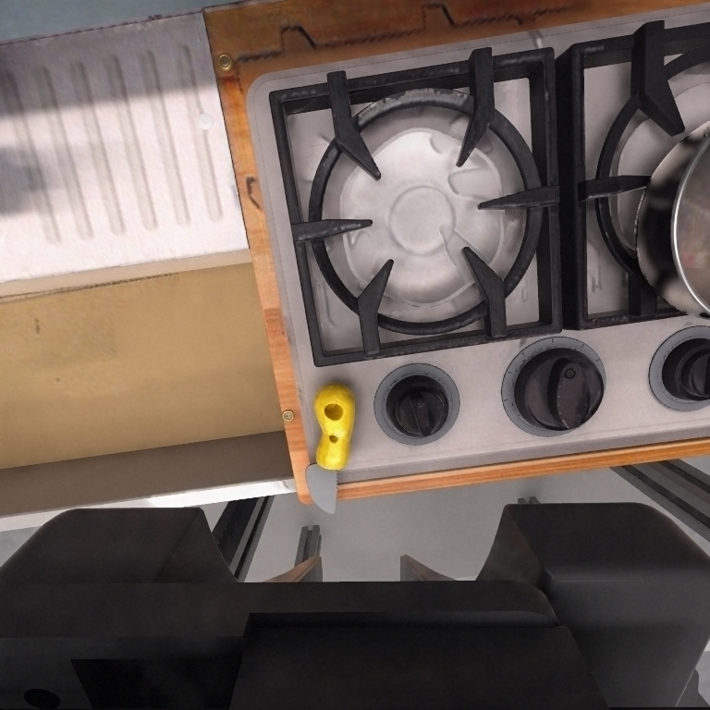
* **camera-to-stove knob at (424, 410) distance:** 0.201 m
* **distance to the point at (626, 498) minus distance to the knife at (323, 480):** 0.610 m
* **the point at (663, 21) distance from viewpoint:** 0.166 m
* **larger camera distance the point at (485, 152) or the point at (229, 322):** The point at (229, 322)
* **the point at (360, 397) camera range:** 0.223 m
